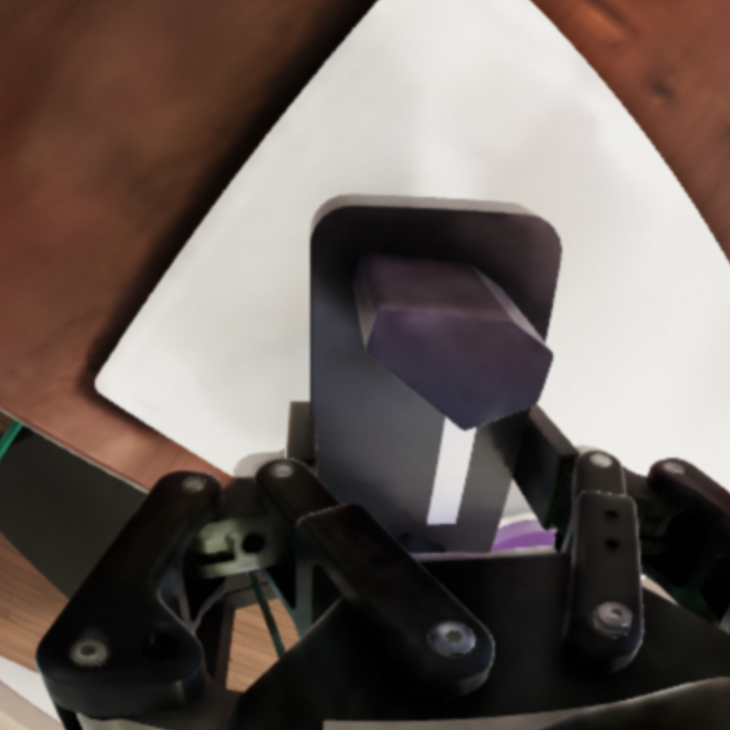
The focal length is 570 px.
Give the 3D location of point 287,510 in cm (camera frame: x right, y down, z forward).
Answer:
(-1.4, 2.7, 10.4)

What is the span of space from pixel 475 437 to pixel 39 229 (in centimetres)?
15.8

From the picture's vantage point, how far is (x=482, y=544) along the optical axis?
0.179 m

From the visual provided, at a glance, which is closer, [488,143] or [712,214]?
[488,143]

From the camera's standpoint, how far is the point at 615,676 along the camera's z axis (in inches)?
2.71

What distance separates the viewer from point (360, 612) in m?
0.080

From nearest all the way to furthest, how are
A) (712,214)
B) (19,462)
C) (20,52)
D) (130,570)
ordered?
(130,570) → (20,52) → (712,214) → (19,462)

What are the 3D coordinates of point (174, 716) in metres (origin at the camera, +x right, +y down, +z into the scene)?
(-0.025, 0.050, 0.066)

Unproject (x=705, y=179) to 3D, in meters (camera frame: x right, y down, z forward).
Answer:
(0.131, -0.068, 0.183)

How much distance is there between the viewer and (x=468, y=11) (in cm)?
14.4

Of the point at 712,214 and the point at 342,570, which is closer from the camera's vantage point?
the point at 342,570

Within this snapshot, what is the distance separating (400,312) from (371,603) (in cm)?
4.8

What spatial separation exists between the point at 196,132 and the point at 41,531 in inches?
42.43

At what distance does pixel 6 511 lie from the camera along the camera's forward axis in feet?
3.080

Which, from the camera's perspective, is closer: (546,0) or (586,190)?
(546,0)

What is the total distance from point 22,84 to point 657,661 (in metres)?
0.218

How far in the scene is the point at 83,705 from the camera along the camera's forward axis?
0.062 m

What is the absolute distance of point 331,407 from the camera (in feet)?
0.482

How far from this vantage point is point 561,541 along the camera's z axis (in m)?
0.132

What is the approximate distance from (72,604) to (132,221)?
136mm

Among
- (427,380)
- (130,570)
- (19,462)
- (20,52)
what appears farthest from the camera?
(19,462)

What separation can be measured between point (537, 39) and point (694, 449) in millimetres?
195

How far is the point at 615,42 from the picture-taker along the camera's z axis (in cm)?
15.7
